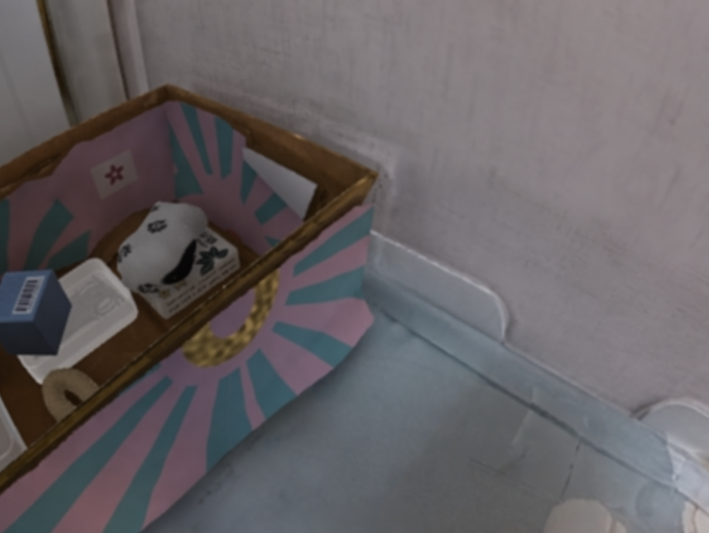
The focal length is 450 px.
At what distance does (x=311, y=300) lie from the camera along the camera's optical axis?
205 mm

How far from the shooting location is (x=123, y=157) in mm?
262

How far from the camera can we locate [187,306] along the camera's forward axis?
0.267 meters

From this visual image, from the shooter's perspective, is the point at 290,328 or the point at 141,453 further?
the point at 290,328

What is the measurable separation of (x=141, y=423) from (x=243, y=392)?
0.056m

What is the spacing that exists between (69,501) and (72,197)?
19.2 cm

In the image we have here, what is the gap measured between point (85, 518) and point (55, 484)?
0.106ft

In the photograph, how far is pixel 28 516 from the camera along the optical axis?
108 mm

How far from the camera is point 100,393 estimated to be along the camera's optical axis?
0.395 feet

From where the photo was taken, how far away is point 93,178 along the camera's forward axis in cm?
25.1

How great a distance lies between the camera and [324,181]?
225mm

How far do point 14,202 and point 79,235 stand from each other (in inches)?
2.07

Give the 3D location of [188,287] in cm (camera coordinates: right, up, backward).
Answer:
(-9.9, -1.3, -25.8)

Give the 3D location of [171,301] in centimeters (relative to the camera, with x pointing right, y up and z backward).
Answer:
(-10.8, -2.1, -25.2)

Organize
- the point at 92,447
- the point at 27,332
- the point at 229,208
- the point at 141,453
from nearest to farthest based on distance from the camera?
the point at 92,447 → the point at 141,453 → the point at 27,332 → the point at 229,208

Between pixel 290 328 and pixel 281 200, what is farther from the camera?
pixel 281 200

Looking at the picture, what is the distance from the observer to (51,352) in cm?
20.5

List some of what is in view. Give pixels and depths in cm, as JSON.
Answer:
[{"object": "translucent plastic case", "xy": [105, 290], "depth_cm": 24.4}, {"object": "small blue box", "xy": [23, 314], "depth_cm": 18.6}]
